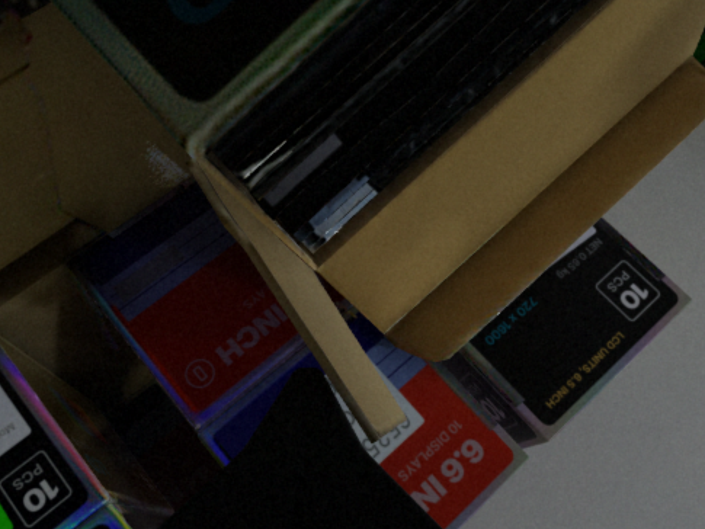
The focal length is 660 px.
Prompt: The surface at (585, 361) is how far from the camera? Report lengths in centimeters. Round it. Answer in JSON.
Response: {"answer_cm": 28}

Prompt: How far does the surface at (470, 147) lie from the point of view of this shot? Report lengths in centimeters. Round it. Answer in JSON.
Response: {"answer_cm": 20}

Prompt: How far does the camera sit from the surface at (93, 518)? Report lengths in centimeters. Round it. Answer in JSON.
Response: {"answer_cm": 24}

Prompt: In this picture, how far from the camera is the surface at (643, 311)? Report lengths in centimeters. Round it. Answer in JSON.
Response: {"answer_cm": 29}

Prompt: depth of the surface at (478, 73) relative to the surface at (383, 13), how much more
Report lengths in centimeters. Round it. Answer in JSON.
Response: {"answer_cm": 6}

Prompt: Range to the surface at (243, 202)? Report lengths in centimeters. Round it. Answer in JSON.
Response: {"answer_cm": 12}

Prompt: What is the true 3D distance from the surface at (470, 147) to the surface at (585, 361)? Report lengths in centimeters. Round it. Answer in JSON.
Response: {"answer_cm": 13}

